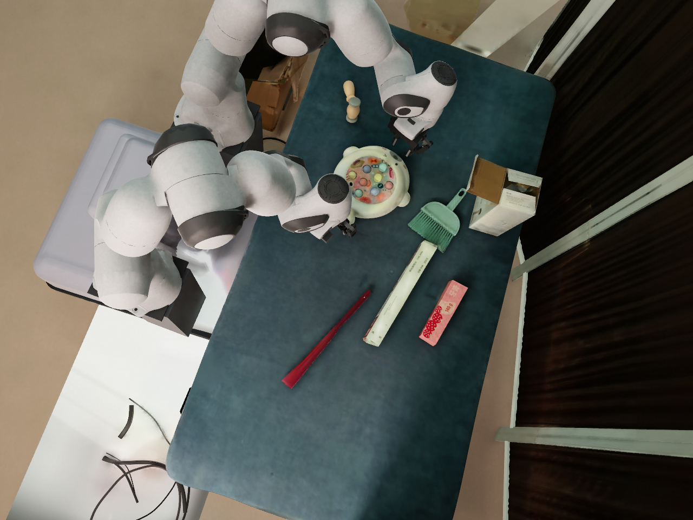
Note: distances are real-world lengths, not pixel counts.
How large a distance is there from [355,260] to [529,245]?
93.4cm

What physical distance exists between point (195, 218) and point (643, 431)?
3.698ft

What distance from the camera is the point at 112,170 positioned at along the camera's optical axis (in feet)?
5.421

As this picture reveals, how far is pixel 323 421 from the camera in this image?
1556 mm

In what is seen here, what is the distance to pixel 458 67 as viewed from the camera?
186.7 cm

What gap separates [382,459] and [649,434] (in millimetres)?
629

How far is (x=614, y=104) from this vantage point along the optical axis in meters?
1.694

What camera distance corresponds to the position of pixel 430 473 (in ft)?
5.092

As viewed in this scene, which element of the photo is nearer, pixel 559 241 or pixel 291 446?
pixel 291 446

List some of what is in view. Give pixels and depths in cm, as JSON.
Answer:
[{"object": "long pink box", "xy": [433, 329], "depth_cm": 161.6}, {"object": "open cardboard box", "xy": [523, 207], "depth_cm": 160.6}, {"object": "dark red folded fan", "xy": [288, 381], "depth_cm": 155.3}, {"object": "small green brush", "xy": [444, 221], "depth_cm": 172.3}, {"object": "beige mallet", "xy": [351, 111], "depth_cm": 173.1}]

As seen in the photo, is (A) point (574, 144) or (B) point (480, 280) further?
(A) point (574, 144)

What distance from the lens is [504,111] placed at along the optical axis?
1845 millimetres

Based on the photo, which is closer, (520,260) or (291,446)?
(291,446)

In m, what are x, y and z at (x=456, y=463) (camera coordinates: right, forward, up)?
(0.282, 1.565, -0.524)

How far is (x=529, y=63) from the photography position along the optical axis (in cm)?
260.1

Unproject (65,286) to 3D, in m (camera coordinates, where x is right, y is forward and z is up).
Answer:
(-0.921, 1.999, -0.088)

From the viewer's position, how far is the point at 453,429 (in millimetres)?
1587

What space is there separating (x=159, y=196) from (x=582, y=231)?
138.2cm
